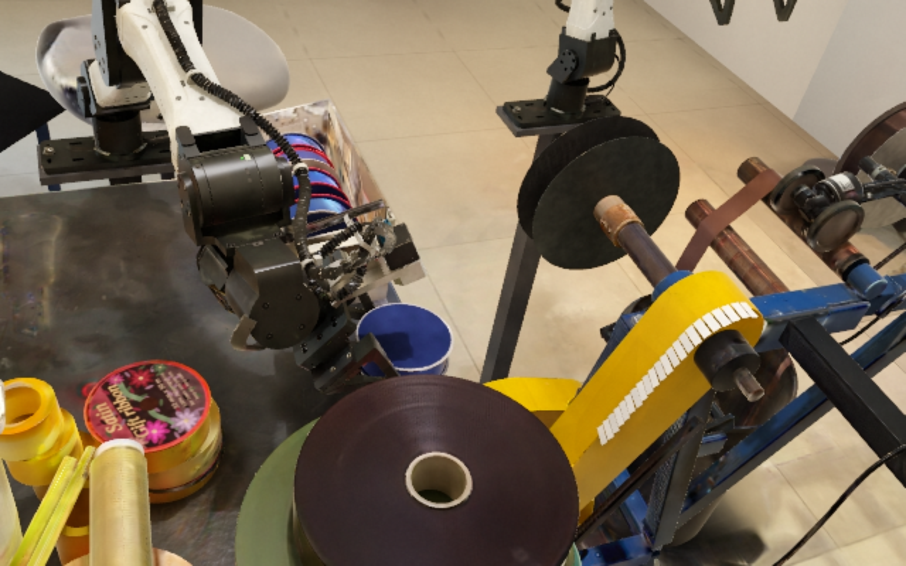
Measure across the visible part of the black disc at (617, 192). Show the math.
Physical size ≈ 21.9 cm
Opposite edges: (539, 254), (671, 151)
Size in the image = √((671 − 539)² + (254 − 151)²) = 167 px
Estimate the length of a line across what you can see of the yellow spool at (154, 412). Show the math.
Physical size ≈ 10.1 cm
Opposite edges: (97, 382), (205, 440)
Size in the image = √((205 − 97)² + (440 − 382)²) = 123 px
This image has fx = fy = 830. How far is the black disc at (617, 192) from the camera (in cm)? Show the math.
Depth = focal length × physical size / size in the image = 830 × 21.9 / 167 = 108.8 cm
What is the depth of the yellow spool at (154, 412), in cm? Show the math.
Depth = focal length × physical size / size in the image = 830 × 10.1 / 123 = 68.2 cm
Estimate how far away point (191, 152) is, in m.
0.645
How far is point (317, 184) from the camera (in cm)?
90.6
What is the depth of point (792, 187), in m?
1.134
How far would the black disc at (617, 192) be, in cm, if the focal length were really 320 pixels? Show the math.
Depth = focal length × physical size / size in the image = 320 × 21.9 / 167 = 42.0 cm
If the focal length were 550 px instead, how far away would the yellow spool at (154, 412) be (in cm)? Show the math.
Depth = focal length × physical size / size in the image = 550 × 10.1 / 123 = 45.2 cm
